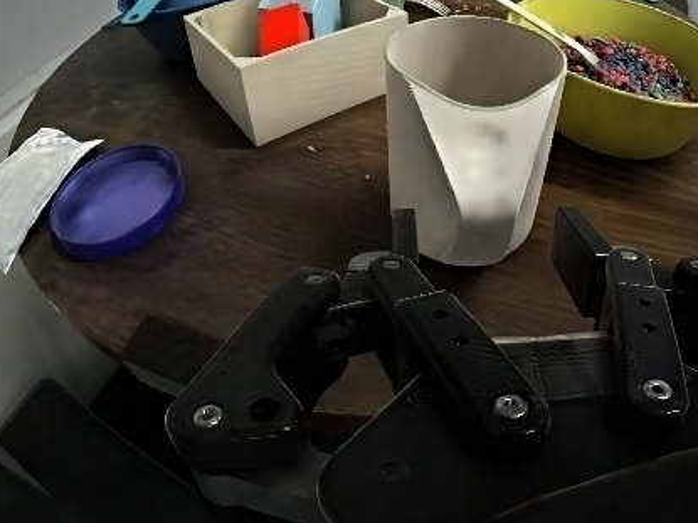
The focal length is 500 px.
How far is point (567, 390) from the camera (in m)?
0.082
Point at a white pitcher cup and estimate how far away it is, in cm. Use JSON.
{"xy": [483, 115], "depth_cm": 18.3}
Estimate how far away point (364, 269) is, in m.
0.131
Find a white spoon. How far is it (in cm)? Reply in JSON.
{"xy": [571, 44], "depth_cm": 33.3}
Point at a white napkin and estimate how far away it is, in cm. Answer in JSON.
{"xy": [41, 160], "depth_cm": 31.6}
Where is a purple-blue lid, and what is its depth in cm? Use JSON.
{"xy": [128, 184], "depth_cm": 30.2}
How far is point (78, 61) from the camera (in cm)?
45.9
